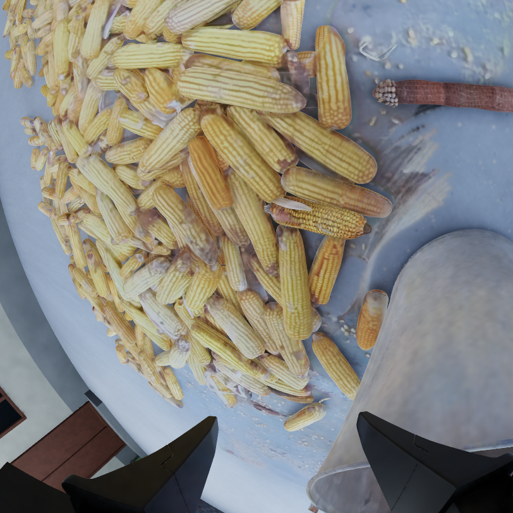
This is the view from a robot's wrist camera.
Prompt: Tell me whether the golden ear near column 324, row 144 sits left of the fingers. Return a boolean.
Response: False

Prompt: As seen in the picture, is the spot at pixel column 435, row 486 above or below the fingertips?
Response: Below

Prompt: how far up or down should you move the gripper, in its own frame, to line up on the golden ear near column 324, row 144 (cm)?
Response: up by 18.2

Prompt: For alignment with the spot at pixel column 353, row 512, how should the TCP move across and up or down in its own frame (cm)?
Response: right by 9.0, down by 25.0

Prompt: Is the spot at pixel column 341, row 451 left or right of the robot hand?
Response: right

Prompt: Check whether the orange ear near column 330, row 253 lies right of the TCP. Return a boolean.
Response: True

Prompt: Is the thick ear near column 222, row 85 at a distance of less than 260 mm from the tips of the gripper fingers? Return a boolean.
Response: False

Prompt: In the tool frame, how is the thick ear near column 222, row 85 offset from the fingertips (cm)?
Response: left by 7.7, up by 27.5, forward by 29.4

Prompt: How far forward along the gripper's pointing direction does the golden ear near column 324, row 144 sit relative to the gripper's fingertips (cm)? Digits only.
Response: 28.5

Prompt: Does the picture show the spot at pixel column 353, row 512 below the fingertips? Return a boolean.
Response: True

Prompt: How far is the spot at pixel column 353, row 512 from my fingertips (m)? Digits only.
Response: 0.273

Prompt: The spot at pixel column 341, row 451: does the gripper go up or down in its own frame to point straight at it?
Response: down

